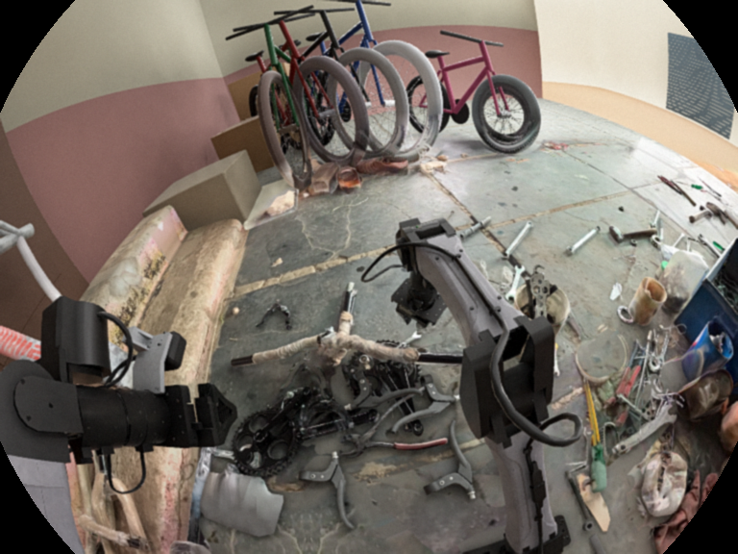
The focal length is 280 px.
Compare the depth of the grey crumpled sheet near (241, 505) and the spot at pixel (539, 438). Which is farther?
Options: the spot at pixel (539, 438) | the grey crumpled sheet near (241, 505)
the grey crumpled sheet near (241, 505)
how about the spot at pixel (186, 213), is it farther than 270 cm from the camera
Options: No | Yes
No
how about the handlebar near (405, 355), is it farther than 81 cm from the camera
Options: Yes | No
No
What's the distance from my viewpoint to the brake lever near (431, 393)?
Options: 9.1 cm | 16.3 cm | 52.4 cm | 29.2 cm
52.4 cm
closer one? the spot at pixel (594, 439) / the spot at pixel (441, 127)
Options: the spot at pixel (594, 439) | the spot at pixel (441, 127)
the spot at pixel (594, 439)
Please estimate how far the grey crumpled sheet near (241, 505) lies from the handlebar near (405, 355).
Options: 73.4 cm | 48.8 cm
48.8 cm
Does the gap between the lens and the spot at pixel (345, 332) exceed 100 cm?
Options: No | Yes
No
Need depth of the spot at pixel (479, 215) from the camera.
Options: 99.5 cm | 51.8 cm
99.5 cm
